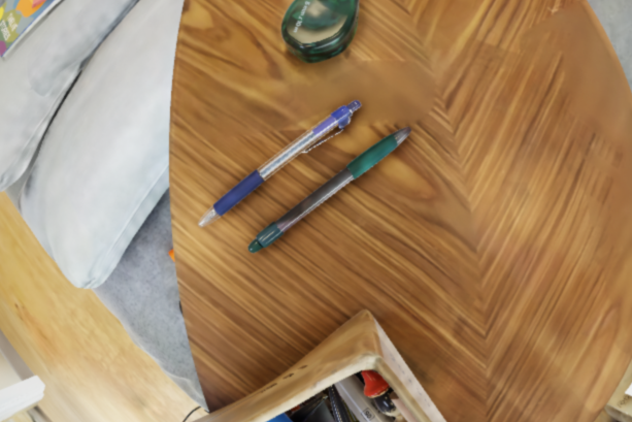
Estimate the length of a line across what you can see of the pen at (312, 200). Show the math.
Real size ≈ 13.8 cm
Endpoints: (248, 250), (410, 126)
Apparent size = √((410 - 248)² + (250 - 126)²) = 204 px
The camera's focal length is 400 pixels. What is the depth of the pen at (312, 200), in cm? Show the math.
Distance from the camera = focal length · real size / apparent size = 400 · 13.8 / 204 = 27.1 cm
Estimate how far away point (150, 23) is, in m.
0.541
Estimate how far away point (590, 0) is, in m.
0.722
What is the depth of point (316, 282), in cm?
26.9
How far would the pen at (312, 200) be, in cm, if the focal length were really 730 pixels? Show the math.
Distance from the camera = focal length · real size / apparent size = 730 · 13.8 / 204 = 49.4 cm
